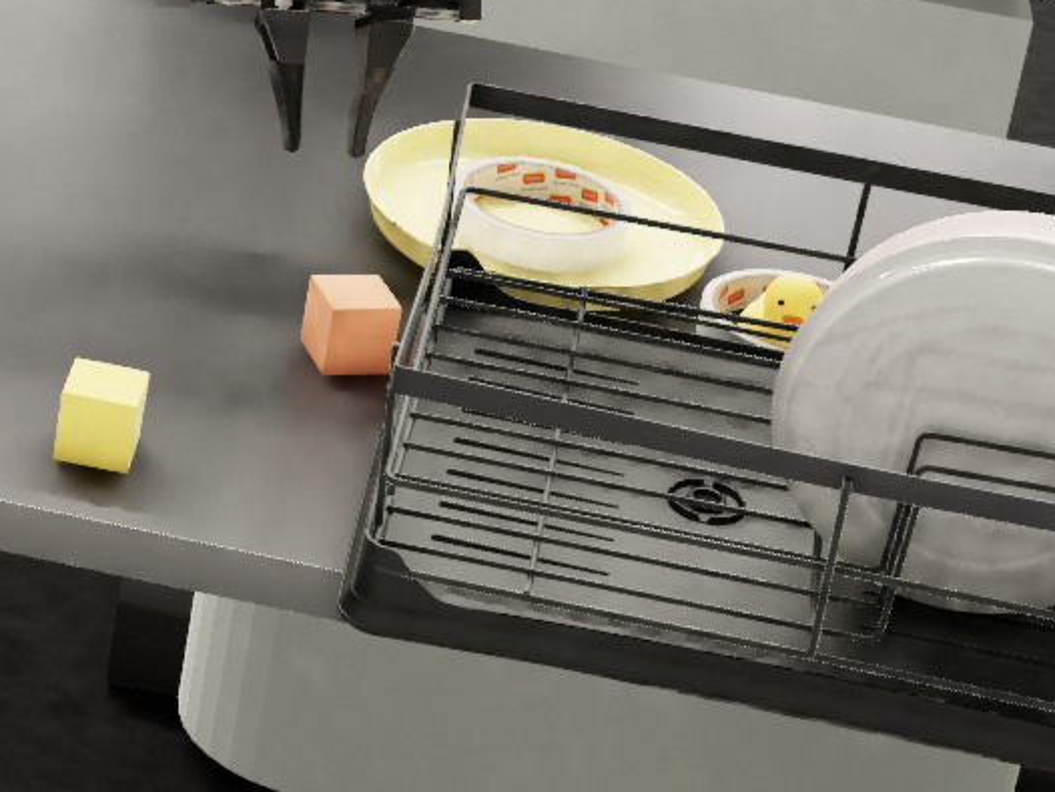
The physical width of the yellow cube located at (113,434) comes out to 0.04 m.
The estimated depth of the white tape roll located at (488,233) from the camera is 2.18 m.
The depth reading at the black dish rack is 2.06 m.
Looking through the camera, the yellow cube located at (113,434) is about 1.95 m away.
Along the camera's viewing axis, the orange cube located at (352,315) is 2.05 m out.
